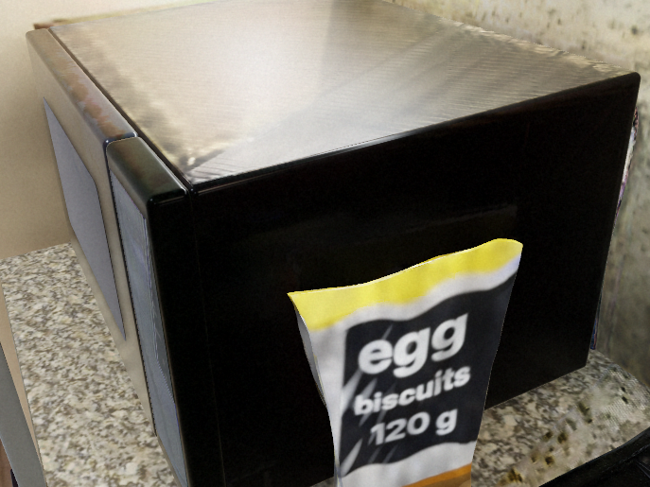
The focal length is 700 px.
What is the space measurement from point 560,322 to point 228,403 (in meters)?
0.37

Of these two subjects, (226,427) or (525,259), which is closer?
(226,427)

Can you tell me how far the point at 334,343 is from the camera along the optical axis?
499mm

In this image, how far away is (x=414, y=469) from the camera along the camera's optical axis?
59.4 centimetres

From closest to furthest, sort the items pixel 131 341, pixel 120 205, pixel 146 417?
pixel 120 205 < pixel 131 341 < pixel 146 417

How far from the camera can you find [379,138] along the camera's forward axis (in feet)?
1.78

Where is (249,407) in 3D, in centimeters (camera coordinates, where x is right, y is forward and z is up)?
(-6.4, 58.6, -13.8)

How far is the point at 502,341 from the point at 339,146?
0.982 feet

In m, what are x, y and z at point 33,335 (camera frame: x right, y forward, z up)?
(-0.386, 0.910, -0.122)

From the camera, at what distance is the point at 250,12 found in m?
0.95

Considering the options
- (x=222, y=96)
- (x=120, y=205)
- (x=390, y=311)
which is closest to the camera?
(x=390, y=311)

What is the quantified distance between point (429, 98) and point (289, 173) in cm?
17.6

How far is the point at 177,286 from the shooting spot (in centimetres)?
50.3

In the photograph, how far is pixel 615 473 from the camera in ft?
2.00

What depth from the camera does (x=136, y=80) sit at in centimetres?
70.9

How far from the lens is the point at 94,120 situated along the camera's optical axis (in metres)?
0.61

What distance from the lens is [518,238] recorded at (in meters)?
0.66

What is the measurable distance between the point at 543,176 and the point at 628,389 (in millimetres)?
306

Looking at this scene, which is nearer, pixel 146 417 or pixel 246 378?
pixel 246 378

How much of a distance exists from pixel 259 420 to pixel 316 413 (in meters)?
0.06

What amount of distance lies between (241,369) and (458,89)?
1.024 feet

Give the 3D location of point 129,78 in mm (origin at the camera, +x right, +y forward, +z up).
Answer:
(-203, 718, 172)

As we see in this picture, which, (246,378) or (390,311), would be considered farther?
(246,378)
